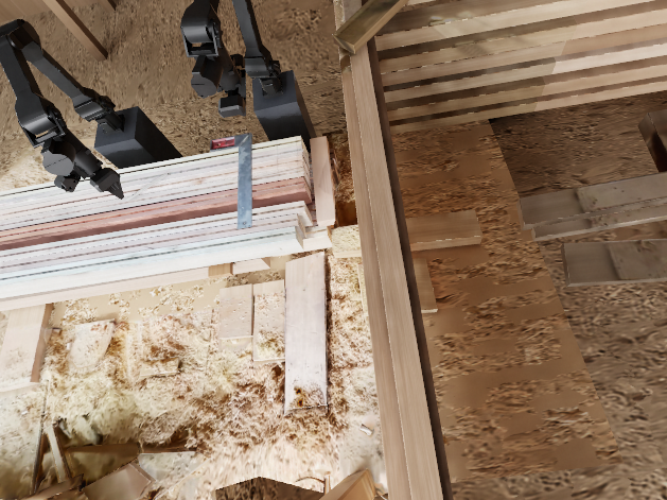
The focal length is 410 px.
The length of the long board at column 312, row 273 is about 1.4 ft.
The true width of the long board at column 312, row 273 is 0.4 ft.
